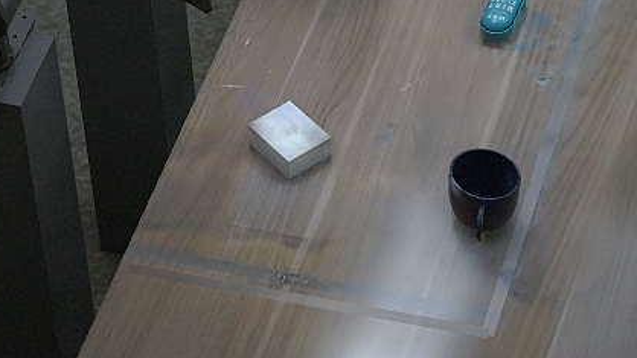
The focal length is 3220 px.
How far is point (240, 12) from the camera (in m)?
4.452
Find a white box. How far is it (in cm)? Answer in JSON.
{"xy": [297, 150], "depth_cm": 420.8}
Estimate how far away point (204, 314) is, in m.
4.066
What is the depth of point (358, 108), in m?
4.295
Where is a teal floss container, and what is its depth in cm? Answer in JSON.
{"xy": [508, 2], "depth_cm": 436.3}
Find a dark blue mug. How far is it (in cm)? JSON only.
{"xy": [482, 185], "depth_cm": 415.1}
